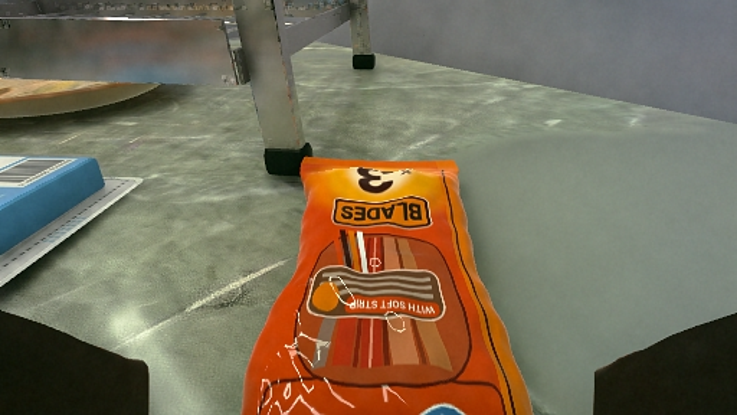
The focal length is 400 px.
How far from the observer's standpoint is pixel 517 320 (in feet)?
0.409

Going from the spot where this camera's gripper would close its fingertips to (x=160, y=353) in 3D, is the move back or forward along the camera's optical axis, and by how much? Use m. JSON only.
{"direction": "forward", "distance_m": 0.043}

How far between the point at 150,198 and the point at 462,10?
36.7cm

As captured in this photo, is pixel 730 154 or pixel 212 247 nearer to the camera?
pixel 212 247

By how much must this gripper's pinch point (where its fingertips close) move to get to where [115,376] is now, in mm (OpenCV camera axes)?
(-41, 1, -8)

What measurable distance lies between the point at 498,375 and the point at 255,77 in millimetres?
161

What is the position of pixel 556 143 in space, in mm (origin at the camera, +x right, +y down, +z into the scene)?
(117, -40, 247)

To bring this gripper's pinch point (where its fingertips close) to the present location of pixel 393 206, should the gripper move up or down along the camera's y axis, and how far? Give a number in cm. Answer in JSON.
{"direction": "up", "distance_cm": 2.7}

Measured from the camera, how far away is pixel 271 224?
0.566 feet

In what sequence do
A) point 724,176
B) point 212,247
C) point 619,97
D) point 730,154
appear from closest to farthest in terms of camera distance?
1. point 212,247
2. point 724,176
3. point 730,154
4. point 619,97

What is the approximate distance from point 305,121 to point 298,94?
73 millimetres

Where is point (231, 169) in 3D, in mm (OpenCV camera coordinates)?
(-76, -21, 220)

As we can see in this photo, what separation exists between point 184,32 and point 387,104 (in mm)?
176

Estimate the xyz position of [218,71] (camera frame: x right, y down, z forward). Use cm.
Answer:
(-6.7, -6.1, 17.8)

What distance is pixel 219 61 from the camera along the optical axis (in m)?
0.175

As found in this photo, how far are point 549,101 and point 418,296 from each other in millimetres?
280

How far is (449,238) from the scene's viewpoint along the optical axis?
0.409 feet

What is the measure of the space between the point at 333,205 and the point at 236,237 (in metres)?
0.051

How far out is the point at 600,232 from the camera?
0.541 feet

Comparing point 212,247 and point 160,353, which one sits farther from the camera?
point 212,247

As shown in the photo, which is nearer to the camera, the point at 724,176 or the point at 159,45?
the point at 159,45

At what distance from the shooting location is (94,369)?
0.060 metres

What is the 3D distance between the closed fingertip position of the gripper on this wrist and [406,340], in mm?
19

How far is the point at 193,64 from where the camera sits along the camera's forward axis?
6.99 inches

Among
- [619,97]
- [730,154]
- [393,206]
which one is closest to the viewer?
[393,206]

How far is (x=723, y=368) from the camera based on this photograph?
46 mm

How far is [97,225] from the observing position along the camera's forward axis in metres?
0.173
